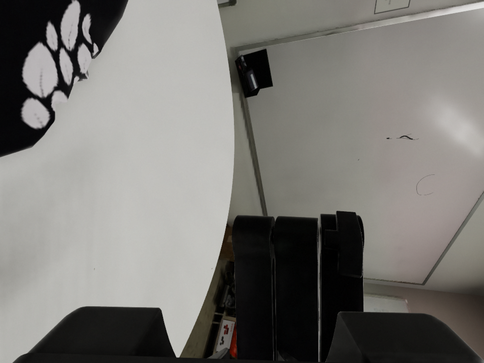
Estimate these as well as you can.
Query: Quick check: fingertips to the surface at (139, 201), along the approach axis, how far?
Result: 16.3cm
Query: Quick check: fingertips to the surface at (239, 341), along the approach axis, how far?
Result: 1.0cm
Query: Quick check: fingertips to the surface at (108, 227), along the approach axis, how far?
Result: 11.3cm
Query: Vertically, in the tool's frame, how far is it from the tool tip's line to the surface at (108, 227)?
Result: up: 2.9cm
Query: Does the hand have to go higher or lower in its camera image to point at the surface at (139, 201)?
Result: up
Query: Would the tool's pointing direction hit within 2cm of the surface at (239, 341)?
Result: yes
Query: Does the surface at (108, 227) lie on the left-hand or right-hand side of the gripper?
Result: left
